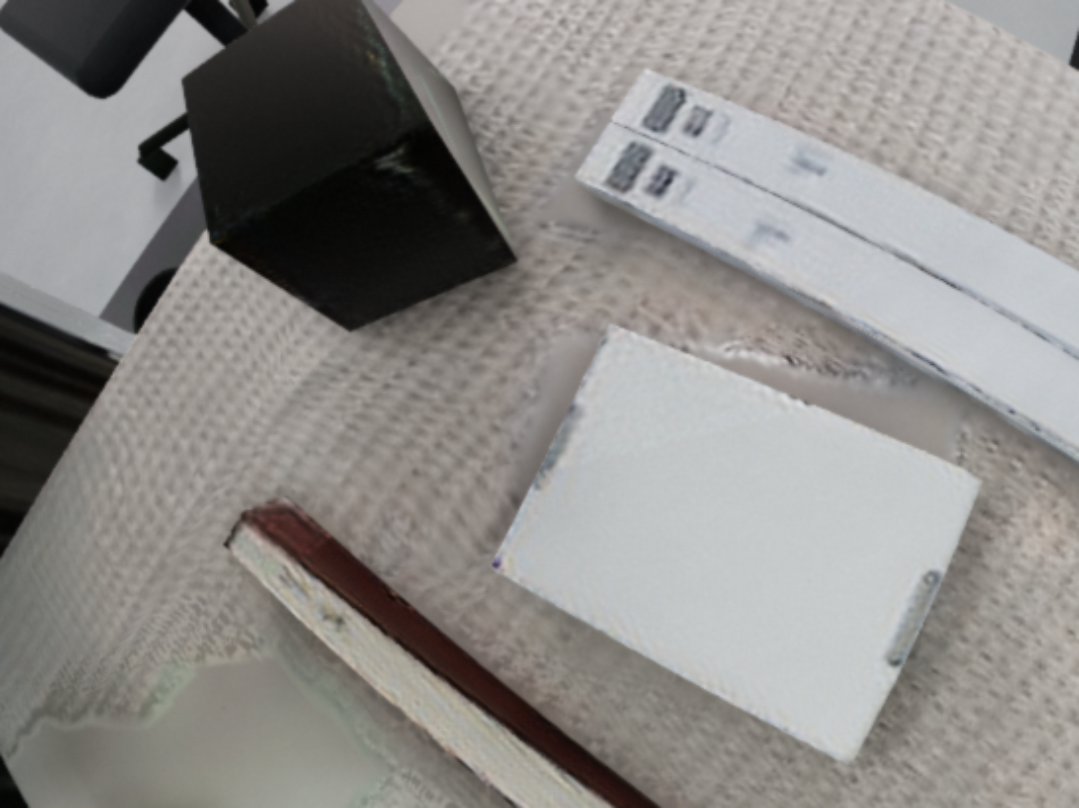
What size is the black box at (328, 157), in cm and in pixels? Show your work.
Real size: about 13.7 cm
Opposite edges: (270, 16), (394, 313)
Size in pixels = sqrt((394 - 270)^2 + (313 - 16)^2) = 322 px
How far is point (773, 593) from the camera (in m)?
0.231
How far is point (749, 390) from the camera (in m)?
0.255
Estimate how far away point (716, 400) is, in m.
0.259
